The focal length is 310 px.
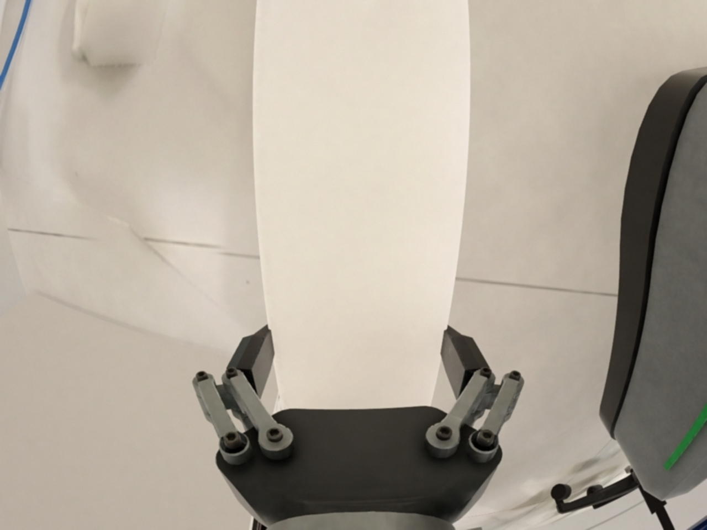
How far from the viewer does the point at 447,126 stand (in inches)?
4.99

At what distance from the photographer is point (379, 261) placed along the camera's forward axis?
0.488ft

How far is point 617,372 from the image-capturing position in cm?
28.0

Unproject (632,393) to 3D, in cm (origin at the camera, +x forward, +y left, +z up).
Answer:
(25.2, -34.2, -15.8)

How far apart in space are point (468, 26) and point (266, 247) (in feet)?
0.478

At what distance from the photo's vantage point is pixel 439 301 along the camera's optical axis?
156mm

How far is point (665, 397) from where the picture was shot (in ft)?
0.604

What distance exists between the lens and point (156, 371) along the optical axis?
28.1 centimetres

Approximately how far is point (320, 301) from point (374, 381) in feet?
0.196

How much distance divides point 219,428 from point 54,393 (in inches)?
11.92

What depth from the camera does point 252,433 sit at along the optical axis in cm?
9.2

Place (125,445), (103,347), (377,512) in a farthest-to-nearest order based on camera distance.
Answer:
(103,347), (125,445), (377,512)

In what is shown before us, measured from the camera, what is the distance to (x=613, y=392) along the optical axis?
29.6cm

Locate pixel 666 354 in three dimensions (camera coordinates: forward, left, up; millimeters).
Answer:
(182, -298, -86)

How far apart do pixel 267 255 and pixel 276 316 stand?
33mm

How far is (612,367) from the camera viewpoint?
291mm

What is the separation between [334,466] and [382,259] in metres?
0.095

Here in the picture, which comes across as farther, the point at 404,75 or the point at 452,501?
the point at 404,75

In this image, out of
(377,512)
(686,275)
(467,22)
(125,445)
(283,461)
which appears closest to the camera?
(377,512)

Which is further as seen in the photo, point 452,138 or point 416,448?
point 452,138

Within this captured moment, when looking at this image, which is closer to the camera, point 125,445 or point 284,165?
point 284,165

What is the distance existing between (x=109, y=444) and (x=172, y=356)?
13.3cm

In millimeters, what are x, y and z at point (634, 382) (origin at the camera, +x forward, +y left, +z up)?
(246, -333, -139)
